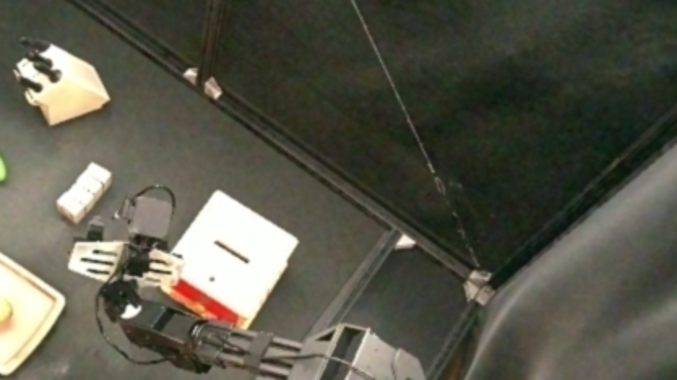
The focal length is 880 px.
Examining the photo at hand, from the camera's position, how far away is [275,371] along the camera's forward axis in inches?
36.17

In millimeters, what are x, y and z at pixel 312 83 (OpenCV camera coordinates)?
(-40, -163, 1340)

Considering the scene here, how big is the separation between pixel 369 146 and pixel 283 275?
0.821 ft

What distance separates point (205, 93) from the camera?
4.946 ft

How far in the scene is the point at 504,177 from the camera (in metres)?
1.242

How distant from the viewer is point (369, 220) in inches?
58.79

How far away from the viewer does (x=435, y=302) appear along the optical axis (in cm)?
145.7

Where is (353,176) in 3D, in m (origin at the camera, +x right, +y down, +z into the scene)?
(0.024, -0.023, 1.476)

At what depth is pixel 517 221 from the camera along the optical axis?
1303mm

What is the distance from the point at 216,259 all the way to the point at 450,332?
412 mm

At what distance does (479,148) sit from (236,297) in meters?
0.408

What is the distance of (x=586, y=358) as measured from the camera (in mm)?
765

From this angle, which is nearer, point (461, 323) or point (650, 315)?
point (650, 315)

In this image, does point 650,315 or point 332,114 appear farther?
point 332,114

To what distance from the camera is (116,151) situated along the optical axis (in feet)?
4.734

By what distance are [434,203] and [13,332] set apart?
0.669m

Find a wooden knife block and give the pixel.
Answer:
[80,96]

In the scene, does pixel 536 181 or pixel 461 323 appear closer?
pixel 536 181
